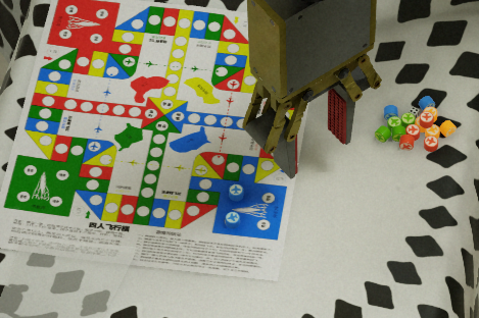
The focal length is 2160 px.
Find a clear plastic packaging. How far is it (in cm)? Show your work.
Location: (54, 286)
Endpoints: (7, 280), (116, 291)
Span in the image = √((116 - 7)² + (291 - 280)²) = 110 px
Physical span ≈ 8.8 cm
Distance = focal length × physical span / span in the image = 2160 × 8.8 / 110 = 172.8 cm
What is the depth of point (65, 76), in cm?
185.2
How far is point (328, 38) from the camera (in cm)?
161.5
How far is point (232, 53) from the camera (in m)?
1.869
